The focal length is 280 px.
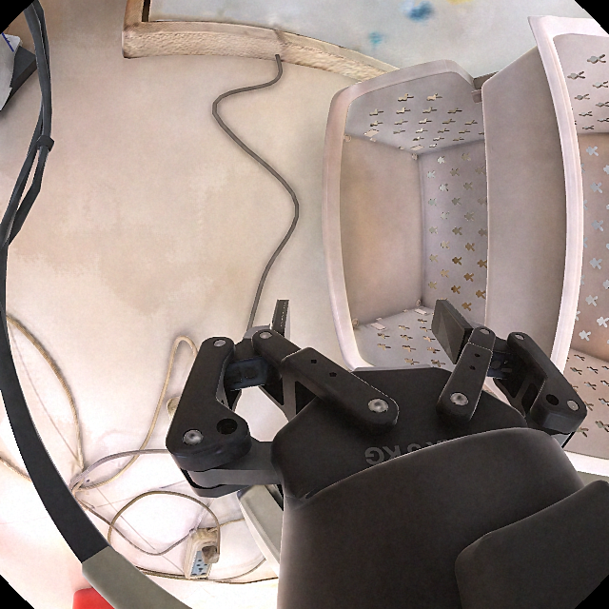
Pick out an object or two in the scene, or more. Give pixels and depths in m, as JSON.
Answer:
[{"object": "electric cord", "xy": [112, 479], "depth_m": 0.267}, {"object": "power strip", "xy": [193, 545], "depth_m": 0.332}]

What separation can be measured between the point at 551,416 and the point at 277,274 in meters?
0.327

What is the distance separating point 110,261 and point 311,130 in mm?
307

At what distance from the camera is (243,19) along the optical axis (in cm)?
20.3

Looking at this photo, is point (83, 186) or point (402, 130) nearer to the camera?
point (83, 186)

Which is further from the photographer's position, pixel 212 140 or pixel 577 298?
pixel 212 140

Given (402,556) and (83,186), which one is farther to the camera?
(83,186)

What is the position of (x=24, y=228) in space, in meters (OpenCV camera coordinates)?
(-0.298, -0.080, 0.183)

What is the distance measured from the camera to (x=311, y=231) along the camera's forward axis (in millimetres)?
373

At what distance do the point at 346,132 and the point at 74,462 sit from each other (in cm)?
59.9

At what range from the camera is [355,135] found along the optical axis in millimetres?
358

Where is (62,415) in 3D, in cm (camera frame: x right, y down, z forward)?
(-29.7, 13.6, 23.3)

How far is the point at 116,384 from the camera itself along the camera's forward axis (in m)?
0.271

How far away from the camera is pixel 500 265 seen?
17.5cm

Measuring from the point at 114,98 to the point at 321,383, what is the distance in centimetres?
35.7

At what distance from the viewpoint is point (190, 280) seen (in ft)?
0.989

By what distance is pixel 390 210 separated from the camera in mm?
424

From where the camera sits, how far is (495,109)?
0.483 feet
